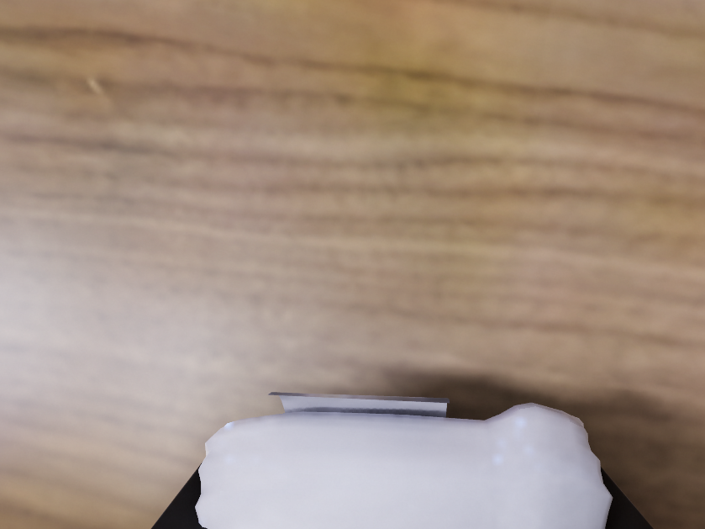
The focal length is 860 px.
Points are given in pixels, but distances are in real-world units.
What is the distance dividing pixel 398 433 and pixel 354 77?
0.078 metres

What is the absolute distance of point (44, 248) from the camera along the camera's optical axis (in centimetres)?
16.9

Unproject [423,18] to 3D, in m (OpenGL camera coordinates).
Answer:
(0.014, 0.049, -0.170)

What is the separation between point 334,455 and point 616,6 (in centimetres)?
10.8

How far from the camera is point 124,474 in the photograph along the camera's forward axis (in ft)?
0.546

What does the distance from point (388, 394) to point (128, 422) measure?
0.050 metres

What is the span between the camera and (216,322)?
168 mm

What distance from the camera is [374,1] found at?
17.1 centimetres

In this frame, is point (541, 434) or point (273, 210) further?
point (273, 210)

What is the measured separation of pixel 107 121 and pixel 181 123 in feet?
0.049

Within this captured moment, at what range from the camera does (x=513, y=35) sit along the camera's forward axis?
0.170 metres

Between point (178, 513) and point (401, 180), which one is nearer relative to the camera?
point (178, 513)

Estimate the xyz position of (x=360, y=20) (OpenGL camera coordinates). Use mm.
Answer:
(2, 49, -171)

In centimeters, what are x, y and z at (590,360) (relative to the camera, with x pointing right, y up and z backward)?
(4.6, -1.9, -16.5)

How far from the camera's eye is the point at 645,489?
0.163 meters

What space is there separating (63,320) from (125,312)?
0.012 m

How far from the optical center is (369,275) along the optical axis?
167mm

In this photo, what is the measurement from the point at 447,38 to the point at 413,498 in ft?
0.310

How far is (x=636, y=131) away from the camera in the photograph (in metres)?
0.168

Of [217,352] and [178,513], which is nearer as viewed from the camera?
[178,513]

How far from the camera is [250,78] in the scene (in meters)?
0.170
